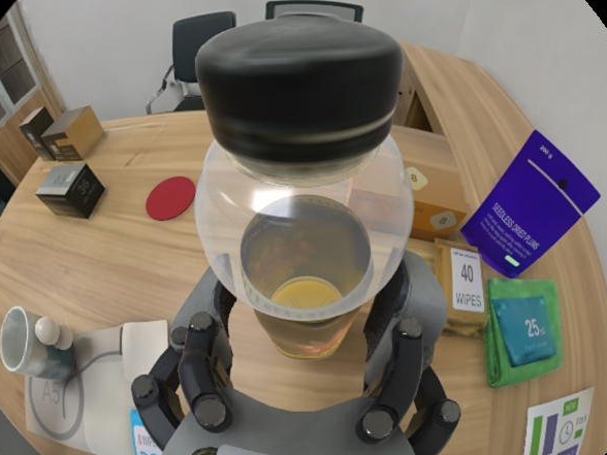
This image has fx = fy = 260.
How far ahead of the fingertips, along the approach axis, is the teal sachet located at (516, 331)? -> About 3 cm along the axis.
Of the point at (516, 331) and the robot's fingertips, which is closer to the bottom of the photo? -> The point at (516, 331) is closer to the bottom edge than the robot's fingertips.
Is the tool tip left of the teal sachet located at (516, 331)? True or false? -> true
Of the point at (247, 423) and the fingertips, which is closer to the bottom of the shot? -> The point at (247, 423) is closer to the bottom edge than the fingertips.
